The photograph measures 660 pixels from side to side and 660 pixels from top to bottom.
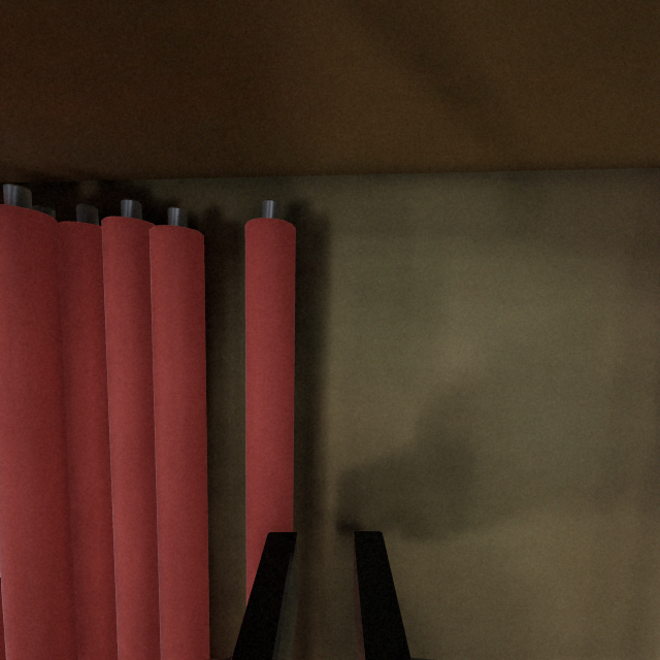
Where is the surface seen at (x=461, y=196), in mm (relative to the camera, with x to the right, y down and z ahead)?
(40, -40, 84)

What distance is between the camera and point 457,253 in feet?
0.279

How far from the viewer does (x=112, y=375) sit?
0.268 feet

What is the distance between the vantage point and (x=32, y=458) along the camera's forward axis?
74 millimetres

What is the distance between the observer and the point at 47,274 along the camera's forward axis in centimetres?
7.5

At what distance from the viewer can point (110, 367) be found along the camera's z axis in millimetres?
82

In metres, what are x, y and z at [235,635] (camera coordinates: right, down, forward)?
(-0.034, 0.110, 0.100)

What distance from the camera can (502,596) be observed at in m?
0.091

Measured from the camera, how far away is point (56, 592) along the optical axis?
0.262ft

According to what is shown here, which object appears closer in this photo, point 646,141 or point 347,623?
point 646,141

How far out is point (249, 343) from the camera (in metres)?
0.079

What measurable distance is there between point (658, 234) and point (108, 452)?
177 mm

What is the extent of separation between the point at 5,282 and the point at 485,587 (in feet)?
0.539

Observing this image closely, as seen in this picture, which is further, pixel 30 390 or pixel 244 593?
pixel 244 593

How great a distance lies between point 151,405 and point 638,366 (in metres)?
0.147

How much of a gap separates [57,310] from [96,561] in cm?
7.9

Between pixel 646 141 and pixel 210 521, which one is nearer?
pixel 646 141
